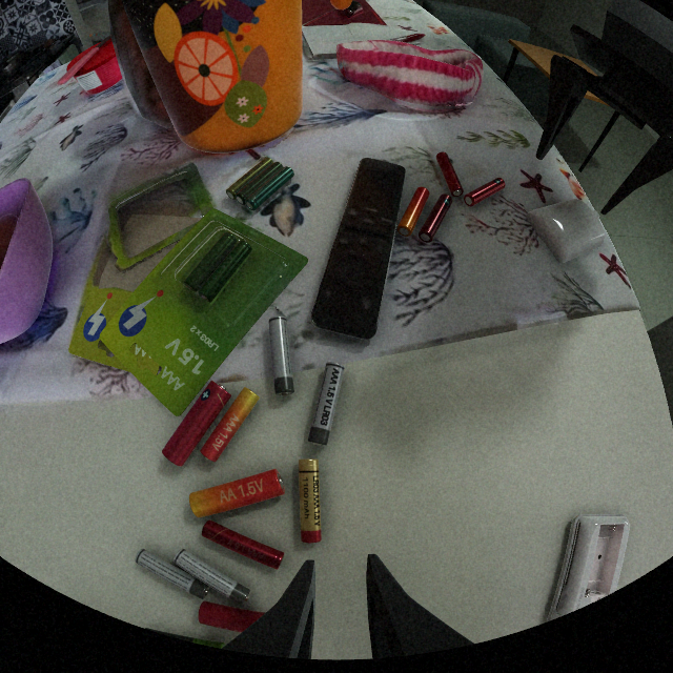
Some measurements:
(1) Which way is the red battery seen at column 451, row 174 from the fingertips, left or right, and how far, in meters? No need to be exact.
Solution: 0.09 m to the right, more or less.
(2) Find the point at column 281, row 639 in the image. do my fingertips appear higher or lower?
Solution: In the image, the fingertips appear higher than the point at column 281, row 639.
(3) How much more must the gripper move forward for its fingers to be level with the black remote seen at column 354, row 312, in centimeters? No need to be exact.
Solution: Still 10 cm.
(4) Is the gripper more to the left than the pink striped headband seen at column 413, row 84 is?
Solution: yes
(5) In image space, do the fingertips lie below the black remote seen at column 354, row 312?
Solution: Yes.
